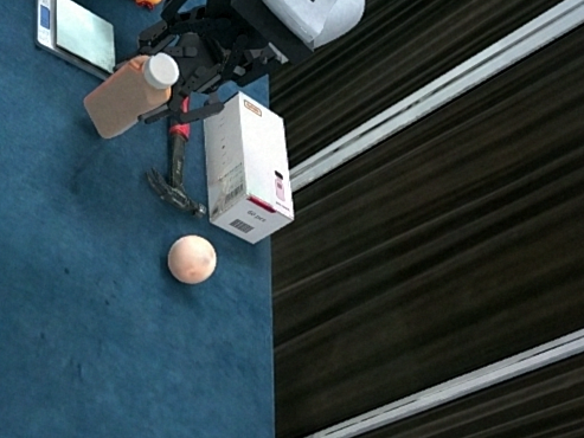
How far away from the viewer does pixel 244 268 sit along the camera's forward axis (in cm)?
122.2

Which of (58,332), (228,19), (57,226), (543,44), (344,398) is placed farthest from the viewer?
(344,398)

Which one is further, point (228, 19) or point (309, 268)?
point (309, 268)

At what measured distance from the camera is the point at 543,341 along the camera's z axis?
3.666ft

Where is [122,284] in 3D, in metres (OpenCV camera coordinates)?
(-0.209, 0.081, 1.013)

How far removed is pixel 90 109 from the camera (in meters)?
1.063

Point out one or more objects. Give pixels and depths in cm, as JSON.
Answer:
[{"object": "light ball", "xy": [198, 261], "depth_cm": 105.8}, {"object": "white box", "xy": [241, 126], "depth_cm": 124.0}, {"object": "brown bottle", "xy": [111, 100], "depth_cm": 102.5}, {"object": "digital scale", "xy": [63, 30], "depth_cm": 112.4}]

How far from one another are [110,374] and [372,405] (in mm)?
479

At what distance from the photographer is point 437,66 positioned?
135.6 cm

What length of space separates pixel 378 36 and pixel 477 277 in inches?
21.02

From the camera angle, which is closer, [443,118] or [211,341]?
[211,341]

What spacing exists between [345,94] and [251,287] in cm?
45.8

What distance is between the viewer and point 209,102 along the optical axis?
3.398ft

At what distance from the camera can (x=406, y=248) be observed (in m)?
1.286

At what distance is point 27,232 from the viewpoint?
936 mm

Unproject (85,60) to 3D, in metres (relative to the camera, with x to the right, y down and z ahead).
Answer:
(-0.285, -0.219, 1.135)

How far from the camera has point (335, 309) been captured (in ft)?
4.406

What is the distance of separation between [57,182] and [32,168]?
36 millimetres
